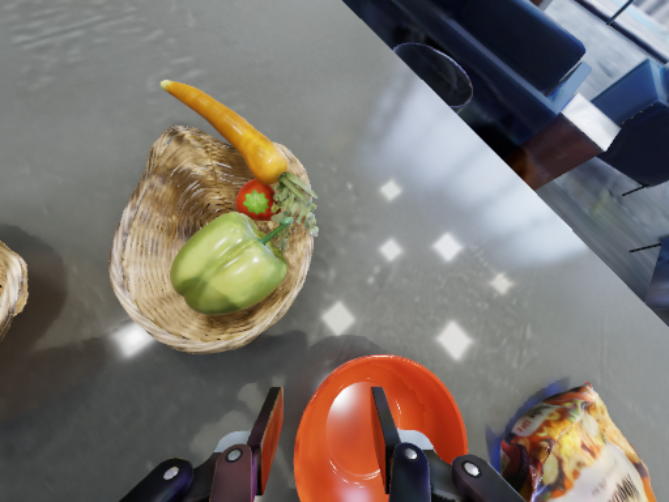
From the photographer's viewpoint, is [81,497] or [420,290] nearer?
[81,497]

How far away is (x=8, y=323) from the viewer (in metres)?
0.141

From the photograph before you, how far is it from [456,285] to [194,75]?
0.479m

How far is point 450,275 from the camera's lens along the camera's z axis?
0.312m

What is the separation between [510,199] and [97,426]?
1.938ft

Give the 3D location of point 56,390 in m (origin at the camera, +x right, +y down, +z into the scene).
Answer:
(-0.227, 0.114, 0.184)

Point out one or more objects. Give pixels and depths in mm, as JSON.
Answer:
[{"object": "orange carrot", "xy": [271, 157], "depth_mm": 215}, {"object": "green bell pepper", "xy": [216, 275], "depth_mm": 167}]

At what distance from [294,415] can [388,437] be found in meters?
0.162

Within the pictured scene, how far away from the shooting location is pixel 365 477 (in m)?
0.203

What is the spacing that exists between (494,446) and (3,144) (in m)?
0.618

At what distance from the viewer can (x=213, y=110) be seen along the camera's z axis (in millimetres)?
216

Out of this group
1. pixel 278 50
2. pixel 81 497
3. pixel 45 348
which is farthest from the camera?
pixel 278 50

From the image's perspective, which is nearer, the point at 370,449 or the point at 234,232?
the point at 234,232

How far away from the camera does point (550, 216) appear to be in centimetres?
40.5

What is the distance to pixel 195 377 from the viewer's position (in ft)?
0.683

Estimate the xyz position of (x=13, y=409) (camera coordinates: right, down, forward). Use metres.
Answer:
(-0.249, 0.123, 0.175)

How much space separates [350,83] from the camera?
404 millimetres

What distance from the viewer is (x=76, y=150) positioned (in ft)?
0.831
